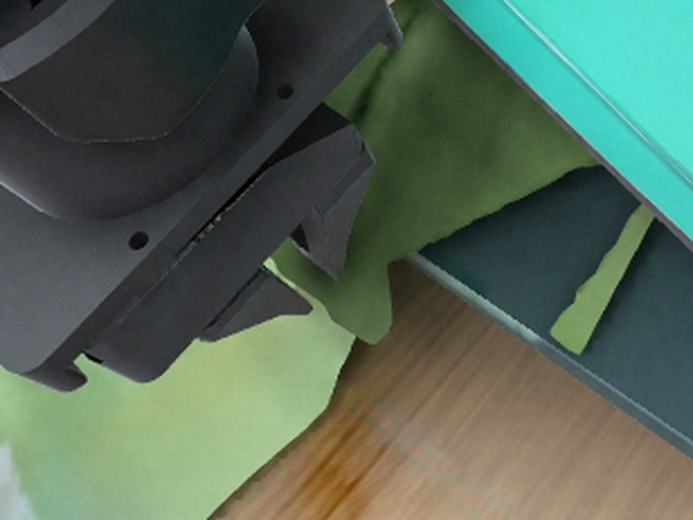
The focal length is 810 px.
Prompt: Guess how far point (516,43) is from the lens. Answer in a sentence.
Response: Measured from the camera, point (516,43) is 19.2 cm away.

Prompt: Can you tell me which is farther away, point (383,66) or point (525,3)? Answer in a sentence.
Response: Seen from the camera, of point (383,66) and point (525,3) the further one is point (383,66).

Prompt: Checking: how far is point (14,172) from my camera right now? Answer in a sentence.
Response: The camera is separated from point (14,172) by 15.5 cm.

Prompt: Please tell me the depth of point (34,127) as seen from the camera. Answer in a sentence.
Response: From where the picture was taken, point (34,127) is about 14.2 cm away.

Prompt: what depth is point (610,237) at
Answer in a sentence.
Response: Point (610,237) lies at roughly 26.4 cm from the camera.

Prompt: Looking at this photo, what's the depth of point (151,237)? Answer in a sentence.
Response: Looking through the camera, point (151,237) is about 16.4 cm away.

Prompt: Now find how far point (34,127) is from point (610,237). Answer in a sentence.
Response: From point (610,237) to point (34,127) it is 18.5 cm.

